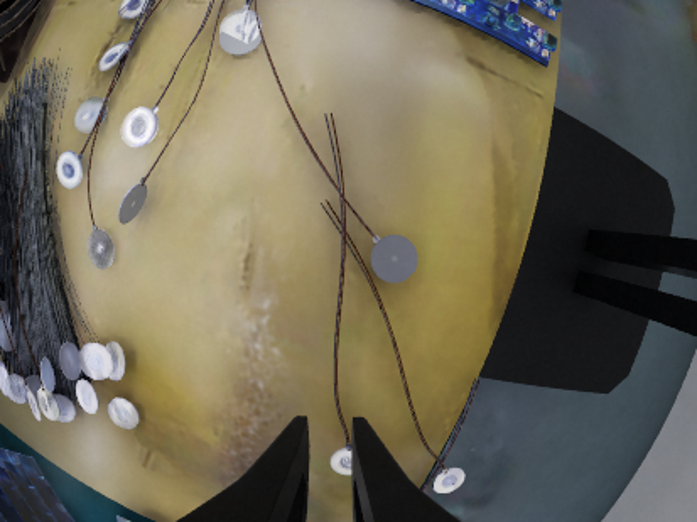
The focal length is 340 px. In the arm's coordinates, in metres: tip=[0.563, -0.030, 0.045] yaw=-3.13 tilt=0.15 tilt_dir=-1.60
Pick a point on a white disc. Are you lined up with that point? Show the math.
White disc: at (341, 458)
Spot straight below the gripper: (332, 371)
Error right in the picture ~ 0.004 m
Error up in the picture ~ -0.041 m
Picture right, in the arm's axes = (cos(yaw), sin(yaw)) = (cos(-3.13), sin(-3.13)) = (-1.000, -0.012)
Picture up, in the arm's axes = (-sin(yaw), cos(yaw)) = (0.012, -1.000)
Move = error right * picture right + error up * picture up = 0.004 * (-1.000, -0.012) + (-0.041) * (0.012, -1.000) = (-0.004, 0.041) m
Goal = tip + move = (0.563, -0.030) + (-0.004, 0.041) = (0.559, 0.011) m
Length of the move = sqrt((-0.004)**2 + 0.041**2) = 0.041 m
Lined up (within 0.02 m)? 0.041 >= 0.02, so no
